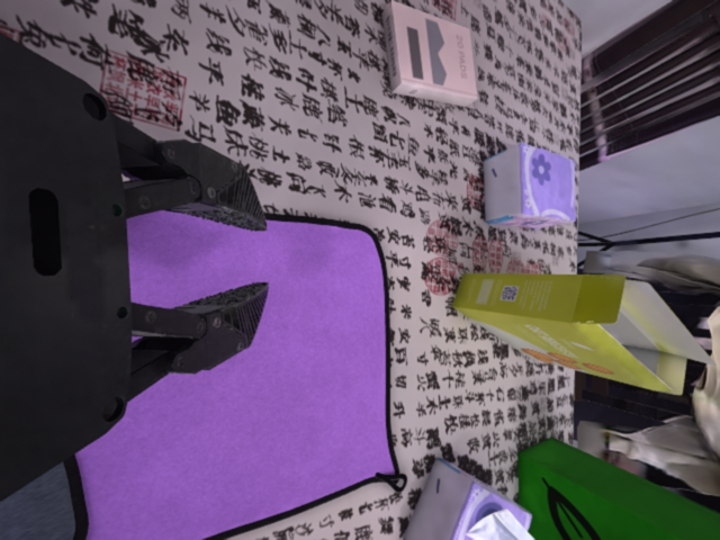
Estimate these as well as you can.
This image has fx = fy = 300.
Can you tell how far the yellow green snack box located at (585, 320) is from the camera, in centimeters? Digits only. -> 25.7
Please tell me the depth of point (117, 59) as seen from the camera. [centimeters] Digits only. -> 22.9
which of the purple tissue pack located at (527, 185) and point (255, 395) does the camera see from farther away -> purple tissue pack located at (527, 185)
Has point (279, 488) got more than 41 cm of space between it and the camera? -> no
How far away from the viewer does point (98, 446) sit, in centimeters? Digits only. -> 21.3
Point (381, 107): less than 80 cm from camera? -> yes
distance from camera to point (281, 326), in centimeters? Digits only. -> 27.9
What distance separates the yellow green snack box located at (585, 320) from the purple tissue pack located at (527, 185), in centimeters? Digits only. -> 19.4
